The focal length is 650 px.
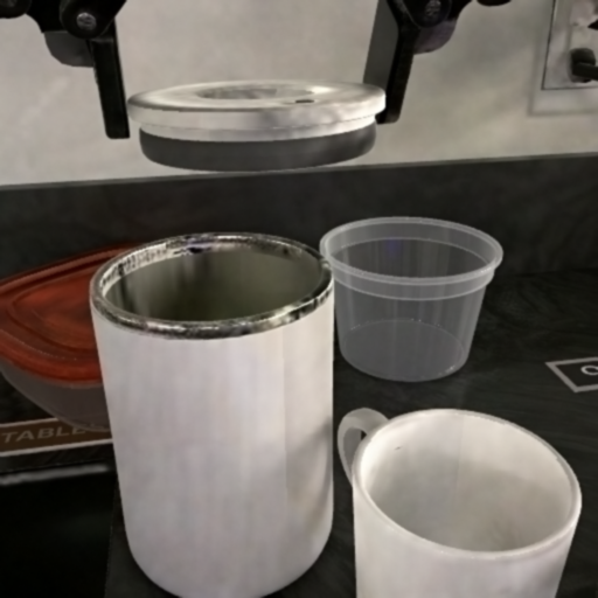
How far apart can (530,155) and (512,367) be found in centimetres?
20.4

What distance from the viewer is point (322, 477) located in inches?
10.55

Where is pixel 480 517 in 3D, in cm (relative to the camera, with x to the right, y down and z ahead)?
(7.1, 8.5, 25.3)

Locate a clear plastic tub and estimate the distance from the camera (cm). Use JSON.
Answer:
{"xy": [418, 312], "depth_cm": 38.7}

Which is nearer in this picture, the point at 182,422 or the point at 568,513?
the point at 568,513

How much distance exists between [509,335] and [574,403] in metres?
0.09

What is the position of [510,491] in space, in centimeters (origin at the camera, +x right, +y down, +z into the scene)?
(7.8, 7.1, 24.0)

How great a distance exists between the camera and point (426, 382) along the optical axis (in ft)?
1.36

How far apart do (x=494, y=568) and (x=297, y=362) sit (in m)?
0.09

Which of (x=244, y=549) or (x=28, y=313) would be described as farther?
(x=28, y=313)

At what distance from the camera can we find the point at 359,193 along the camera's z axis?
0.51 meters

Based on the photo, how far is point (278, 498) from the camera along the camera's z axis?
0.25 meters

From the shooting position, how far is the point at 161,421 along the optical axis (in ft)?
0.75

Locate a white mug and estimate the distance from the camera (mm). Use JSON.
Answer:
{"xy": [450, 492], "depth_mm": 254}

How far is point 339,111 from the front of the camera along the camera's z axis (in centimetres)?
18.0

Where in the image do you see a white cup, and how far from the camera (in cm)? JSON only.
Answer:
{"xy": [243, 400], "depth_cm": 22.4}

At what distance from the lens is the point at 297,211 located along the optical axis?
0.51 metres

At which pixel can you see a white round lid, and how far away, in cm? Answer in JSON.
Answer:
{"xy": [286, 110], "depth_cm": 17.4}

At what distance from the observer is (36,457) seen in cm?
35.3

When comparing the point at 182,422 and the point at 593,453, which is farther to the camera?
the point at 593,453

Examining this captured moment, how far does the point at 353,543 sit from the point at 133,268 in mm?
157
